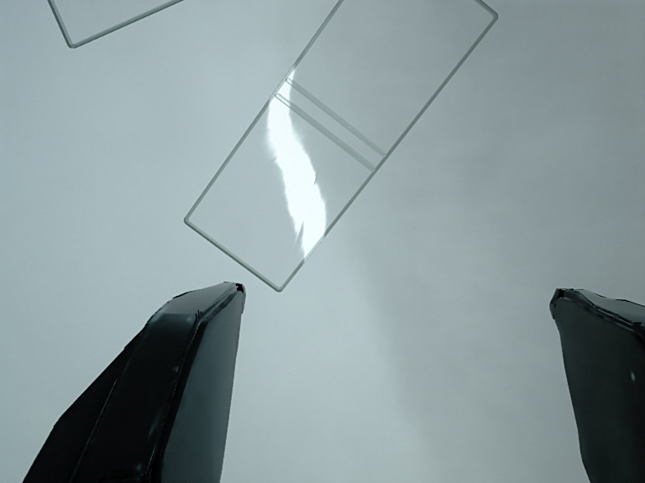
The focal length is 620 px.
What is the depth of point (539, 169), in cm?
19.3
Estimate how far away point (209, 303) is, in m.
0.085
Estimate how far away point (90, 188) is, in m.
0.208
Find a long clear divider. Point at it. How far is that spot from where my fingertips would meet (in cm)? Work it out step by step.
Where the fingertips would meet: pixel (395, 293), depth ≈ 10.9 cm
Long clear divider: pixel (300, 194), depth ≈ 19.7 cm
Forward = object depth - fingertip depth = 19.7 - 10.9 = 8.8 cm
Right of the fingertips ≈ -2.0 cm
Down from the fingertips ≈ -2.4 cm
Total distance = sqrt(forward^2 + right^2 + down^2) = sqrt(8.8^2 + (-2.0)^2 + (-2.4)^2) = 9.3 cm
